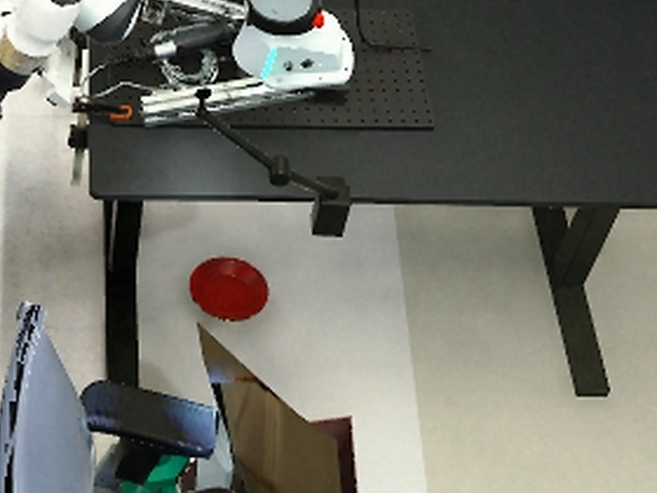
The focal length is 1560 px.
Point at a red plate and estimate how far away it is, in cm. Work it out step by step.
Pixel: (214, 282)
Opposite edges: (190, 287), (266, 287)
Apparent size = 266 - 190 = 76 px
Physical size ≈ 17.1 cm
Distance from the camera = focal length · physical size / apparent size = 1560 · 17.1 / 76 = 351.0 cm
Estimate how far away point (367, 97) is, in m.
2.924
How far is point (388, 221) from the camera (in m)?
3.649
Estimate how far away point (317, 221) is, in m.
2.750
